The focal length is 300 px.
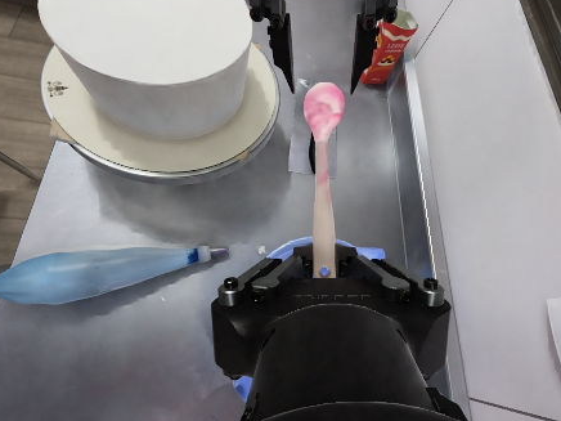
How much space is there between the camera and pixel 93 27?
0.323 metres

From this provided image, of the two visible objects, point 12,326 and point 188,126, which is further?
point 12,326

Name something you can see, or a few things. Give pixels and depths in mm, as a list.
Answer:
- white frosted cake (117,37): 322 mm
- light blue piping bag (48,272): 378 mm
- cake turntable (200,177): 397 mm
- spoon (327,98): 285 mm
- cream round cake board (126,153): 385 mm

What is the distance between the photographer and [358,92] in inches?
25.36

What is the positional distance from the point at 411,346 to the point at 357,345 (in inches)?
1.49

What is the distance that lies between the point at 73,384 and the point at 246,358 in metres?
0.406

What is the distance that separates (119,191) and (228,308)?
44.1cm

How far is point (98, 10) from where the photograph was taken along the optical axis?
0.331 metres

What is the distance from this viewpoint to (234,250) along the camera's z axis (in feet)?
1.575

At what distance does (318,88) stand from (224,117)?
0.521ft

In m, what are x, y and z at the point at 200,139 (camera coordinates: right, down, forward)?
(-0.100, -0.090, 0.406)

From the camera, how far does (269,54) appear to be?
0.643 metres

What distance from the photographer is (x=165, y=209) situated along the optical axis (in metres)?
0.490

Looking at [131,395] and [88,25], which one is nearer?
[88,25]

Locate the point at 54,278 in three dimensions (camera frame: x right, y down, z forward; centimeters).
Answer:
(-25.4, 7.9, 37.8)

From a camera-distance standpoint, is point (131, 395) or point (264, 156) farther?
point (264, 156)

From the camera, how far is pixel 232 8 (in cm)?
36.4

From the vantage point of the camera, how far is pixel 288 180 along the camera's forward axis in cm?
53.9
